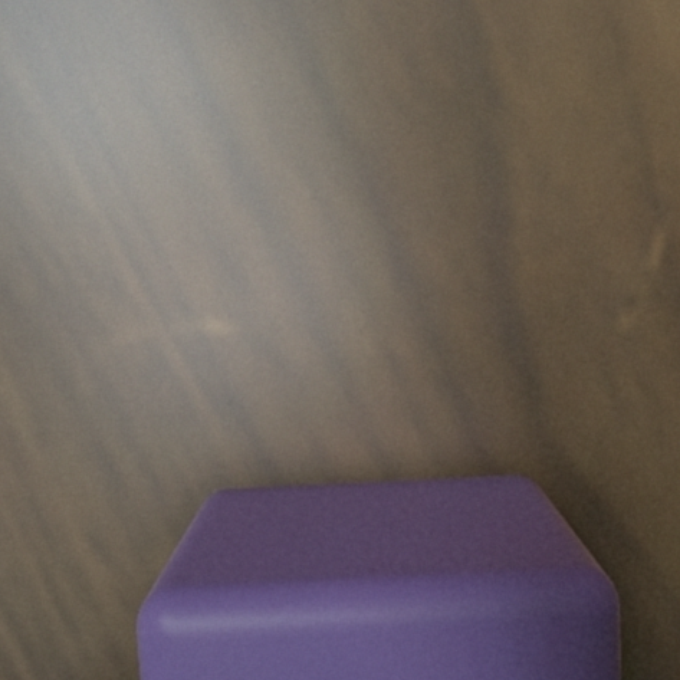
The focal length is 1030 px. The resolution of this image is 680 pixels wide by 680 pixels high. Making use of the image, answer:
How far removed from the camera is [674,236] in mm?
124

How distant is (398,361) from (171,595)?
4.8 centimetres

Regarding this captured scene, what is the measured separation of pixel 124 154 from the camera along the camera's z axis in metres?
0.124

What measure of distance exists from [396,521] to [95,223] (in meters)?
0.051

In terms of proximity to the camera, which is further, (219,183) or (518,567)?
(219,183)

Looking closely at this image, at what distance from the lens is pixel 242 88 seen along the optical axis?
12.3cm

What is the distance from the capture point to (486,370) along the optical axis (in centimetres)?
12.5

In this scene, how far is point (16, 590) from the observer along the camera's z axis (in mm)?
129

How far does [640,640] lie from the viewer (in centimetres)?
12.8

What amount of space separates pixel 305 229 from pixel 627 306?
40 millimetres

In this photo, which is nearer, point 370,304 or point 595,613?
point 595,613

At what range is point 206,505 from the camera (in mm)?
118

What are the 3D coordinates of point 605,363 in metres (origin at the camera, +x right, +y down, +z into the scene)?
(0.032, 0.003, 0.125)

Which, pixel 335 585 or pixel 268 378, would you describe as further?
pixel 268 378

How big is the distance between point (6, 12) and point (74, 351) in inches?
1.59

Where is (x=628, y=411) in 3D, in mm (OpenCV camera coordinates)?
(36, 9, 126)

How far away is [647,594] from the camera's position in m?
0.128

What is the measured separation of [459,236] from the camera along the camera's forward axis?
0.124 m

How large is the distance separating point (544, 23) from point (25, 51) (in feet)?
0.201

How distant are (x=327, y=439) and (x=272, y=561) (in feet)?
0.110

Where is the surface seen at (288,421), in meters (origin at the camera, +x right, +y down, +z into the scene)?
(-0.006, 0.010, 0.126)
